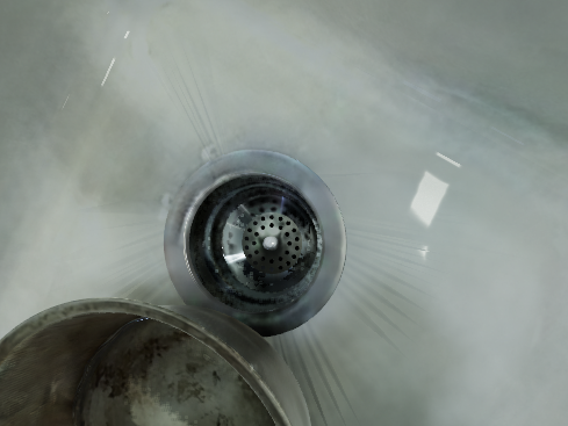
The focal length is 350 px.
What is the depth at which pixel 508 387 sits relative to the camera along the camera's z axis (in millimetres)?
176

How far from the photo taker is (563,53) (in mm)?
120

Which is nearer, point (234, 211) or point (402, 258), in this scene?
point (402, 258)

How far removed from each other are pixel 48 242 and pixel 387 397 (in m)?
0.23

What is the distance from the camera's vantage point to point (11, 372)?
6.30 inches

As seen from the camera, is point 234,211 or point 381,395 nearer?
point 381,395

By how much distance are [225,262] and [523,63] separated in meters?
0.21

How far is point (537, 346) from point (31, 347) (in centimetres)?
25.1

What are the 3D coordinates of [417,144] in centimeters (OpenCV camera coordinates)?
(7.5, -3.7, 19.6)

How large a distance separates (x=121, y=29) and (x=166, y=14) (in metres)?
0.03

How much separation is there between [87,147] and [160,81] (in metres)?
0.06

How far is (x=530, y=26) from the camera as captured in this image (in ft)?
0.39

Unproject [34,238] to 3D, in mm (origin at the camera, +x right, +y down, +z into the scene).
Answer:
(-158, 19, 239)

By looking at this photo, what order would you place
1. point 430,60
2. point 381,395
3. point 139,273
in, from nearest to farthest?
point 430,60
point 381,395
point 139,273

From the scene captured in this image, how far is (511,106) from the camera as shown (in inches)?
6.31

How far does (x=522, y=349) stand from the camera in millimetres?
176

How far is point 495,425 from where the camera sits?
17.5 centimetres

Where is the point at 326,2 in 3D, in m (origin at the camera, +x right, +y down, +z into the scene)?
(0.022, -0.097, 0.178)

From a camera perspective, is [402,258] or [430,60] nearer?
[430,60]

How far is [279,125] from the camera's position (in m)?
0.22

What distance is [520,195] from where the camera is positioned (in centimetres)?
18.2

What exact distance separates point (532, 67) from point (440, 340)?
0.455 feet

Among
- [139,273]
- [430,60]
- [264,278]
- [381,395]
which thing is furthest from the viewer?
[264,278]
